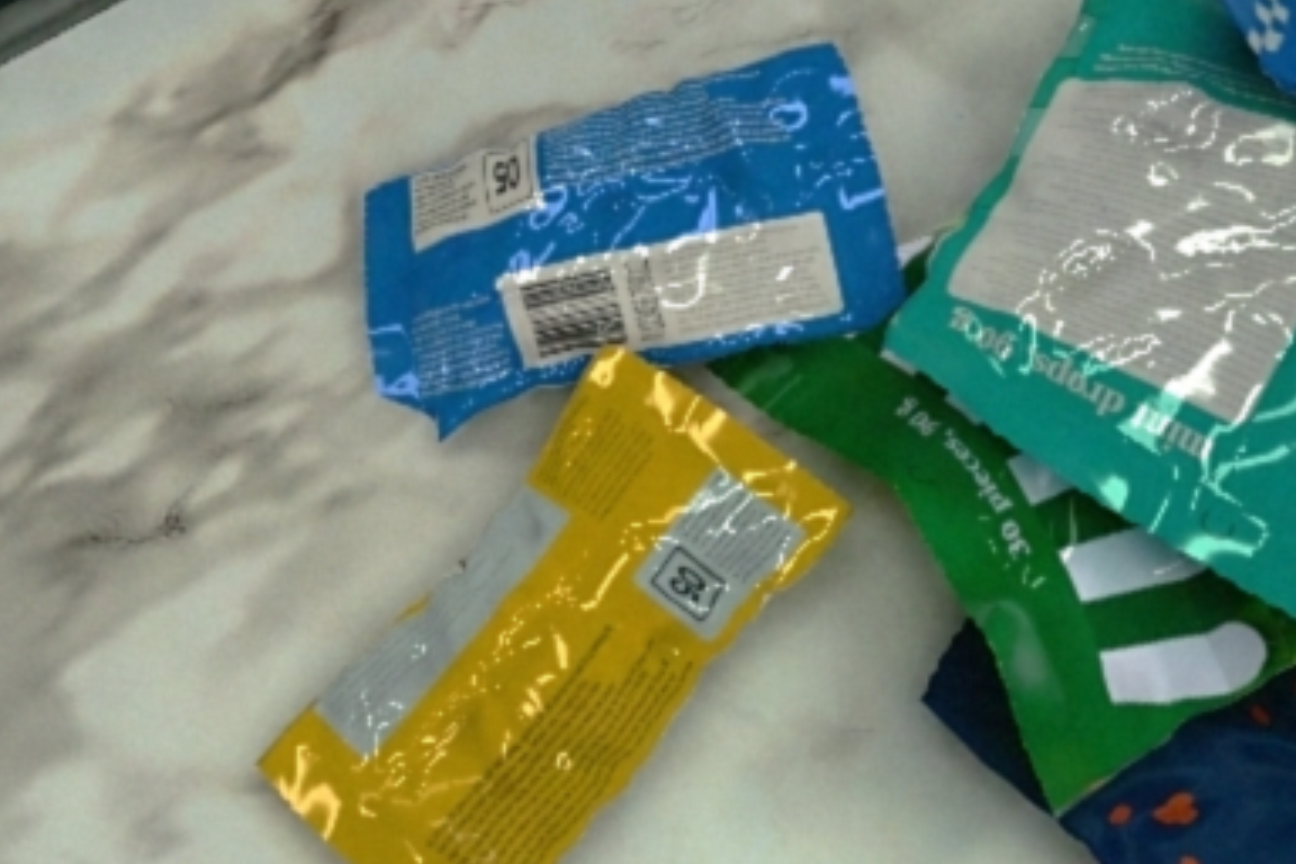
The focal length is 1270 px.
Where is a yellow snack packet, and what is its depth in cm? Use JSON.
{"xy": [464, 676], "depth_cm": 24.9}
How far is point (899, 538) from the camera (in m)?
0.27
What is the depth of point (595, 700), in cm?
24.8
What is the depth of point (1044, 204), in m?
0.25
